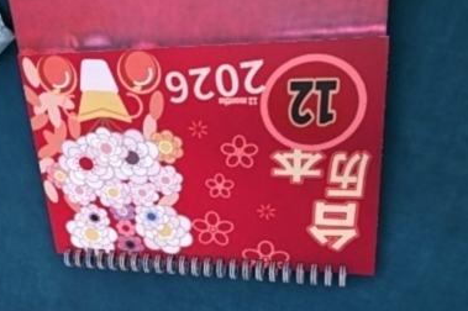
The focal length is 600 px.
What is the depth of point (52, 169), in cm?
40.1
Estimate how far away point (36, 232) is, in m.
0.44
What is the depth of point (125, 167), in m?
0.38
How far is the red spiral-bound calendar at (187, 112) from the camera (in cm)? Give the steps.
Physical size ≈ 21.6 cm
Endpoints: (28, 112), (383, 112)
Apparent size = 383 − 28 = 355 px
Depth = focal length × physical size / apparent size = 600 × 21.6 / 355 = 36.5 cm
